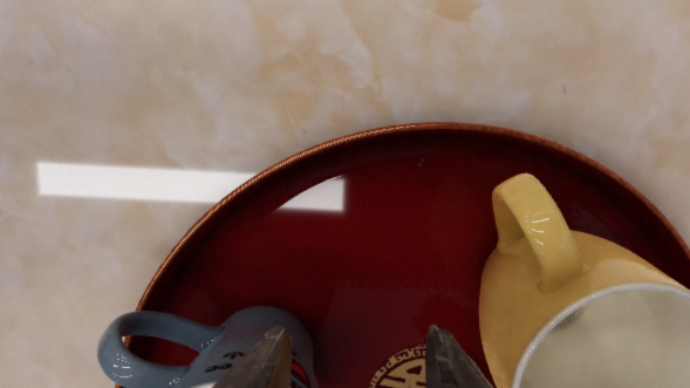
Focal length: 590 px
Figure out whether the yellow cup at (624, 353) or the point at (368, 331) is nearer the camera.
The yellow cup at (624, 353), it seems.
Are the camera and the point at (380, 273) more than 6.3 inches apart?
Yep
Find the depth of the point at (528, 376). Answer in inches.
Its depth is about 10 inches.
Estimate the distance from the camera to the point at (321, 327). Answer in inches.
The depth is 12 inches.
